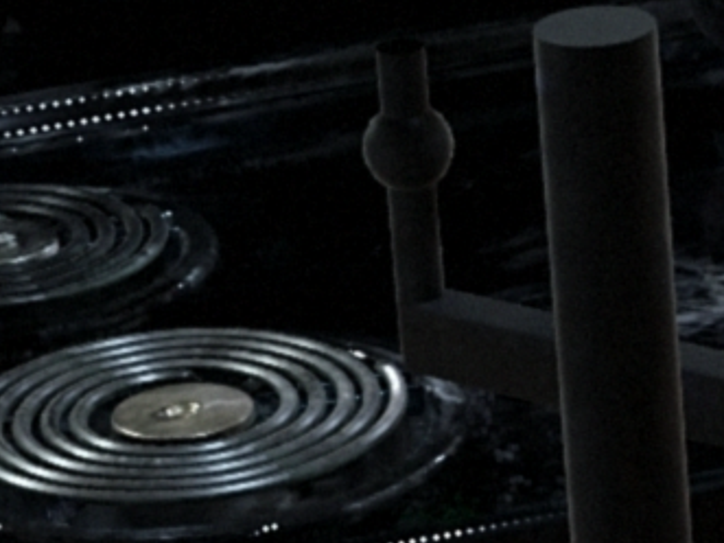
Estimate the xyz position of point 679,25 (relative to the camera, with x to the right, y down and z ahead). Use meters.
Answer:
(0.153, -0.119, 3.067)

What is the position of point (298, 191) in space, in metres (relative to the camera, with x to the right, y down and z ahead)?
(-0.029, -0.037, 2.926)

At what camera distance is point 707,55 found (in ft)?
10.020

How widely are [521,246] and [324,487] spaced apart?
21.5cm

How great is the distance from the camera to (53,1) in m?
3.002

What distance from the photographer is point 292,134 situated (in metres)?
3.001

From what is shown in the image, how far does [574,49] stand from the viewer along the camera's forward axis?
5.864 feet

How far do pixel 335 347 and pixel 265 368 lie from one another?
0.103 ft

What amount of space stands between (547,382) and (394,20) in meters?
0.985

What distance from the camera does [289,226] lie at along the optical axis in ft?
9.460

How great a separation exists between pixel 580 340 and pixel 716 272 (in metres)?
0.967

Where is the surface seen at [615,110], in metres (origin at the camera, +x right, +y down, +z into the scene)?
(0.071, -0.045, 1.793)

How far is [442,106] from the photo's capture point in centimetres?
302.1

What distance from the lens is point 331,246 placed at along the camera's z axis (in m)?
2.855

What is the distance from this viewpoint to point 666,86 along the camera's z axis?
3.022 meters

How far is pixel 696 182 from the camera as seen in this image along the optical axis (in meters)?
2.893
